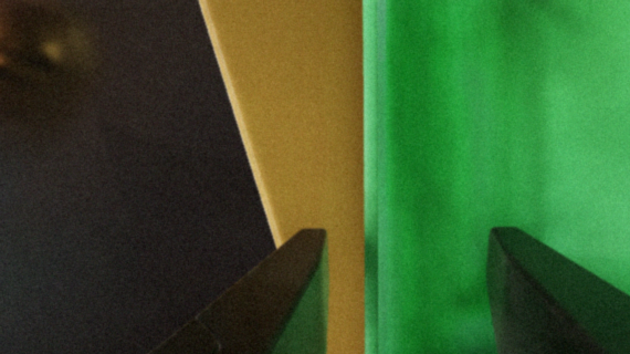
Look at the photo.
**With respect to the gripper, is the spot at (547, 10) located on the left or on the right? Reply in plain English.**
The spot at (547, 10) lies to the gripper's right.

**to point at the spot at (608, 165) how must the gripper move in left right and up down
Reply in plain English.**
In its own frame, the gripper should go toward the spot at (608, 165) by 39 mm right and 6 mm up.

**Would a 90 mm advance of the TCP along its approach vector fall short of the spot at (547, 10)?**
no

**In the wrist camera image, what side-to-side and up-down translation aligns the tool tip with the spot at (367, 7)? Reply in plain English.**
Aligning the claw with the spot at (367, 7) in the gripper's frame takes 7 mm left and 37 mm up.

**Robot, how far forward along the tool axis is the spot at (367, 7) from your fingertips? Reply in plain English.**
Ignoring sideways offset, the spot at (367, 7) is ahead of the fingertips along the tool axis by 17 mm.

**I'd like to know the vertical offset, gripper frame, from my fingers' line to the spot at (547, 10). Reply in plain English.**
In tool coordinates, the vertical delta from the gripper's pointing axis to the spot at (547, 10) is 32 mm up.

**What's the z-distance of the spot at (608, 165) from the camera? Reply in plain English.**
The picture puts the spot at (608, 165) at a depth of 130 mm.

